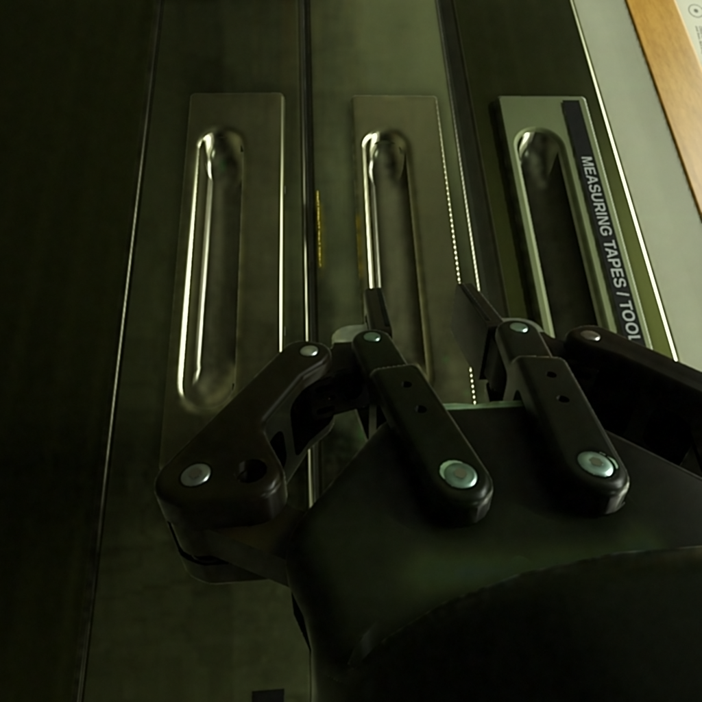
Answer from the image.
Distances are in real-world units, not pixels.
Input: How far off is the spot at x=273, y=460 from the spot at x=432, y=223?
Output: ~16.8 cm
Input: How far off is the spot at x=429, y=148 from the spot at x=383, y=64?
Output: ~7.1 cm
Input: How far off is the spot at x=612, y=464 from the spot at x=110, y=39?
Output: ~32.6 cm
Input: ok so the spot at x=436, y=334 and the spot at x=612, y=464, which one is further away from the camera in this shot
Output: The spot at x=436, y=334
